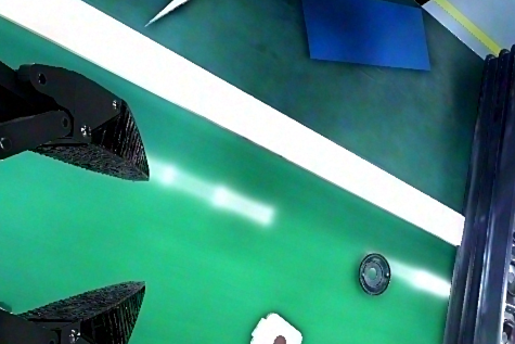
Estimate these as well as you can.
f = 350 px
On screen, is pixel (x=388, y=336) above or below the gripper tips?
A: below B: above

A: below

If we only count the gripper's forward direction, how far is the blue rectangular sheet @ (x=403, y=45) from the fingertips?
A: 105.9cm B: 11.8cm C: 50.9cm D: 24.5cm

D: 24.5cm

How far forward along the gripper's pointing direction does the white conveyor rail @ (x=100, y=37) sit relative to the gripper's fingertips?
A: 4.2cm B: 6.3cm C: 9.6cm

B: 6.3cm

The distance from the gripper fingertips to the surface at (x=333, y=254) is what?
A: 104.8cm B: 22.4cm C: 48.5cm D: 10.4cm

B: 22.4cm

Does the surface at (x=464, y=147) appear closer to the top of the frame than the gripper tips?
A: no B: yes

B: yes

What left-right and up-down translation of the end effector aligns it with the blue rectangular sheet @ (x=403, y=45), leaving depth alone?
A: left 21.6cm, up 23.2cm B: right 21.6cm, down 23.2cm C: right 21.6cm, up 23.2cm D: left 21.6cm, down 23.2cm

C: right 21.6cm, up 23.2cm

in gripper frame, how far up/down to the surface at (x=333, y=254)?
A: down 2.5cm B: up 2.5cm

A: down 2.5cm

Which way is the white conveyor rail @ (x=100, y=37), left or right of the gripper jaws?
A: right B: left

B: left

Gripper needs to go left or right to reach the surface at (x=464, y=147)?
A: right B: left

A: right

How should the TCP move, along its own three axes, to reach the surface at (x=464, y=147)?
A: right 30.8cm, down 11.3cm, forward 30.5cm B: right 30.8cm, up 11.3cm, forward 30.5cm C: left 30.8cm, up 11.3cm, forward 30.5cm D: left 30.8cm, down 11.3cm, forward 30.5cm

B: right 30.8cm, up 11.3cm, forward 30.5cm

